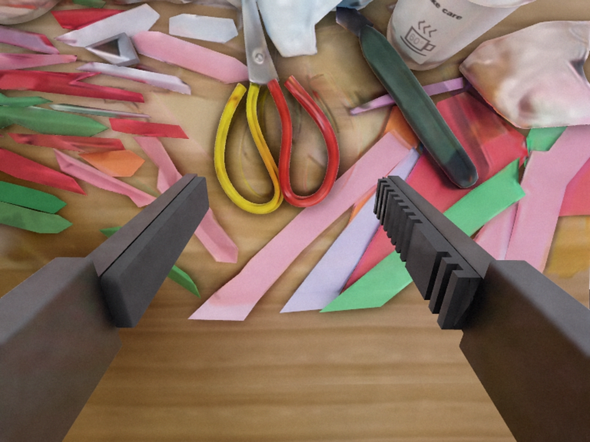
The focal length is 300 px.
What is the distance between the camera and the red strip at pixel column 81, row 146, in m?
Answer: 0.251 m or so.
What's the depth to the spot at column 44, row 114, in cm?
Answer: Around 25.0 cm.
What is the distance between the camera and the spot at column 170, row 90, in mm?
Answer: About 251 mm from the camera.
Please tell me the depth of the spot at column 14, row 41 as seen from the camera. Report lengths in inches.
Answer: 9.7 in.
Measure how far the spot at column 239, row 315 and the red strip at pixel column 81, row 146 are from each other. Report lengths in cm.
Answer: Straight line: 19.6 cm.
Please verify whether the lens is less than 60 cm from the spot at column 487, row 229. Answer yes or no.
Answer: Yes
